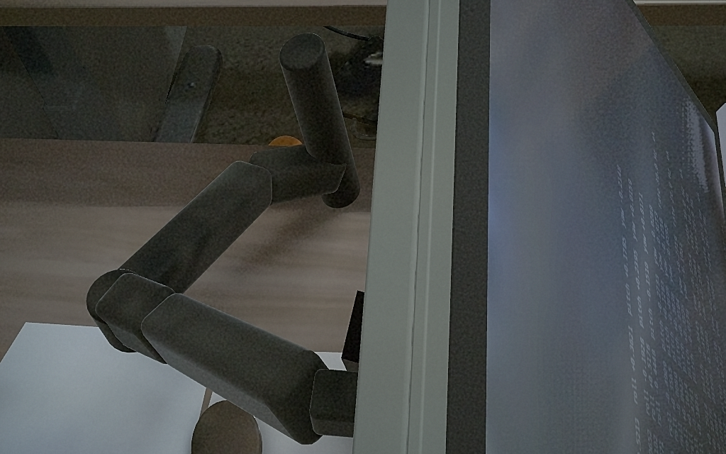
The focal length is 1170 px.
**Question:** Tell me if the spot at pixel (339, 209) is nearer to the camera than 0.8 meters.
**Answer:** no

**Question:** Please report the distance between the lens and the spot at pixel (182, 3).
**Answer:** about 0.985 meters

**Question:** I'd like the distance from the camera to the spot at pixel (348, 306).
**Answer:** about 1.000 meters

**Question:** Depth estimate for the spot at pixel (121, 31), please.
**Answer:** about 1.906 meters

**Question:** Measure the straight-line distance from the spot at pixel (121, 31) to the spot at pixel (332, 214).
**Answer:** about 0.976 meters

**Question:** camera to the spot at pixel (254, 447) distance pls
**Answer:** about 0.926 meters

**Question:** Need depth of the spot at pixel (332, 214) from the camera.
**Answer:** about 1.055 meters

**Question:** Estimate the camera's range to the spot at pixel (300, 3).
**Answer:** about 0.965 meters

